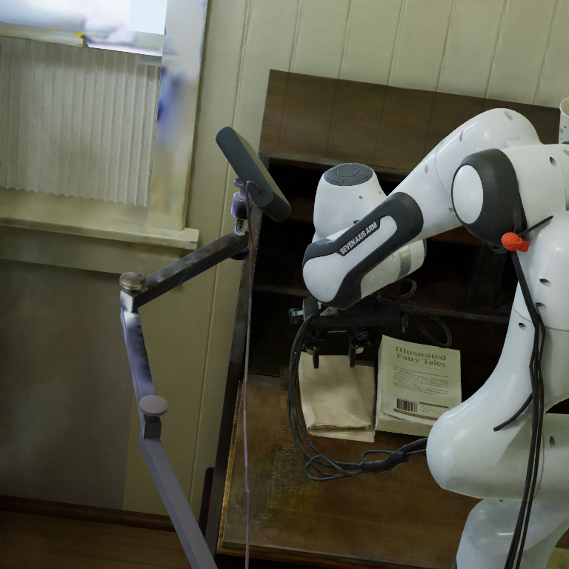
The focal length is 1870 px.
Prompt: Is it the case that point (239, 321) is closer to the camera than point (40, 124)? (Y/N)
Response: Y

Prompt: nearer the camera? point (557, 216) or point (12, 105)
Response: Point (557, 216).

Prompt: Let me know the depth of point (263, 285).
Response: It's about 3.05 meters away.

